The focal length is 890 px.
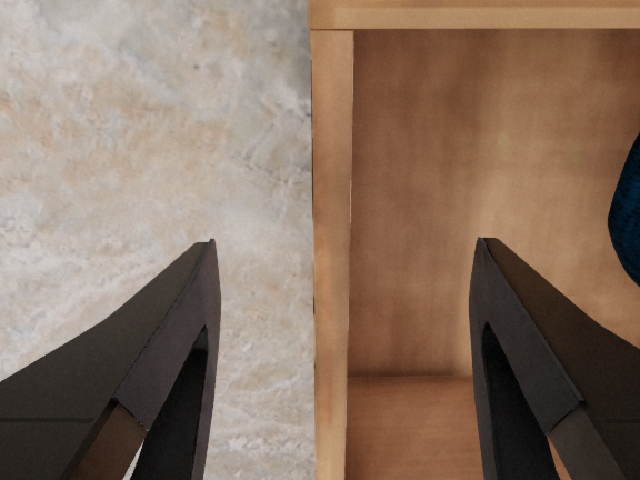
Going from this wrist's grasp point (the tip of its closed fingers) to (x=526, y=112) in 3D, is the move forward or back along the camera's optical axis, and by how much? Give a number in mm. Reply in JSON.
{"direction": "forward", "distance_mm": 24}

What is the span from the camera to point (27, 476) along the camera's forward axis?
0.074 meters

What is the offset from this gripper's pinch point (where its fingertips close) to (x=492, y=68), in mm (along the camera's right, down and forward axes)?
(28, -36, 18)

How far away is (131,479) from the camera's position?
4.88 inches

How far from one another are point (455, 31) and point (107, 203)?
79 millimetres

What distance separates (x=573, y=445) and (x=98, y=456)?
0.151 feet

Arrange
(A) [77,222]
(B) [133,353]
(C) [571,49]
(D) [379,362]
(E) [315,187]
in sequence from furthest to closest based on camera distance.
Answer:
(D) [379,362] → (A) [77,222] → (C) [571,49] → (E) [315,187] → (B) [133,353]

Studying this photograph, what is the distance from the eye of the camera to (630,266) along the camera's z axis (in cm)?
15.8

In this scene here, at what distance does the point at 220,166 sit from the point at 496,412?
3.16 inches

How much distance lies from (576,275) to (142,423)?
0.122 metres

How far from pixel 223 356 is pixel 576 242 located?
86 mm

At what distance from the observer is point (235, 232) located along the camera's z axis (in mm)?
191

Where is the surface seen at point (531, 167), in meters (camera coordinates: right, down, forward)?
(0.042, -0.014, 0.175)

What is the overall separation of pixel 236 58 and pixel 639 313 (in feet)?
0.351

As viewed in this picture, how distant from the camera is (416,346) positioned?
0.206 meters

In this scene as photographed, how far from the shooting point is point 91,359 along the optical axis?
97 millimetres

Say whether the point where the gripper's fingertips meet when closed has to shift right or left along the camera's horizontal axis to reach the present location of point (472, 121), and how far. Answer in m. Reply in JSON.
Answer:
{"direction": "right", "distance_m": 0.025}

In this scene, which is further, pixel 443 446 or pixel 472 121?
pixel 443 446

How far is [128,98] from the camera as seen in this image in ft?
0.560

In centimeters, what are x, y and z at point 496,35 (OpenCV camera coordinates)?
(3.1, -3.7, 15.8)

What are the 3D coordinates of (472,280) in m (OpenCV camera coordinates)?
(0.024, 0.006, 0.142)

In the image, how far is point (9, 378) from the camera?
0.092 metres

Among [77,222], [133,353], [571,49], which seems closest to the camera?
[133,353]

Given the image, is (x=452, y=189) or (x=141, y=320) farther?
(x=452, y=189)

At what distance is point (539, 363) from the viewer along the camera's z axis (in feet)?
0.326

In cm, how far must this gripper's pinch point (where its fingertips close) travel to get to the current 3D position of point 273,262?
5.4

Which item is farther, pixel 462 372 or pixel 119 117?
pixel 462 372
